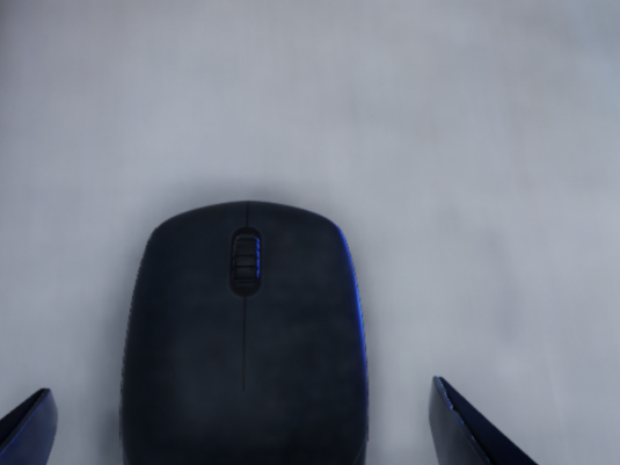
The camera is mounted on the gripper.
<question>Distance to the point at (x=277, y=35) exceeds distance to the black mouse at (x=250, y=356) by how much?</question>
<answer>0.063 m</answer>
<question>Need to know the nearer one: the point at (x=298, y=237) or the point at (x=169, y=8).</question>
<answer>The point at (x=298, y=237)</answer>
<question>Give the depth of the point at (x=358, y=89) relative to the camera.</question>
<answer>0.158 m</answer>
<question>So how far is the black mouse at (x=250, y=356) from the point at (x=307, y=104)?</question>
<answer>0.093 m</answer>
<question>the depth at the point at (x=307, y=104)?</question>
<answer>0.155 m</answer>
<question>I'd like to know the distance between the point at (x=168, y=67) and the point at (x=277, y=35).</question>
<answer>0.042 m</answer>
